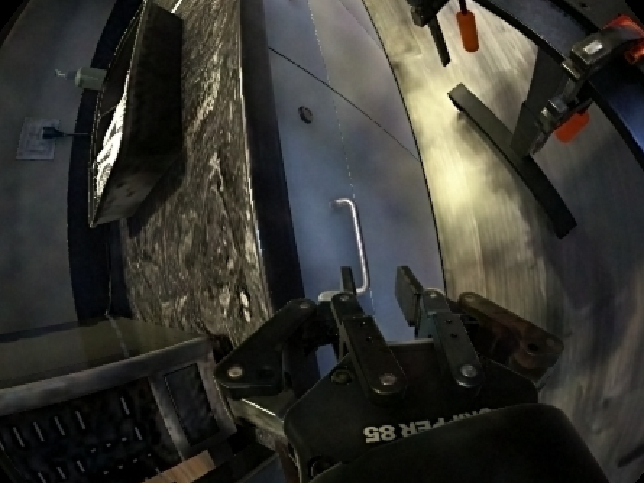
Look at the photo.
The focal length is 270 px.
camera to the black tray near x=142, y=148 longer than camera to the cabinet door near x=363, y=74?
no
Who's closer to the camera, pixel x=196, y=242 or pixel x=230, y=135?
pixel x=230, y=135
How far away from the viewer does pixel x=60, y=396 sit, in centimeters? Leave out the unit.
9.1
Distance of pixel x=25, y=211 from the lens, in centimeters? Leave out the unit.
35.1
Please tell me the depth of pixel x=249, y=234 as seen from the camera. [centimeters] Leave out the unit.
19.6
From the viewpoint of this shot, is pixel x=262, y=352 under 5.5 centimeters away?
no
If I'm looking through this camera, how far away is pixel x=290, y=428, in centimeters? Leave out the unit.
5.9
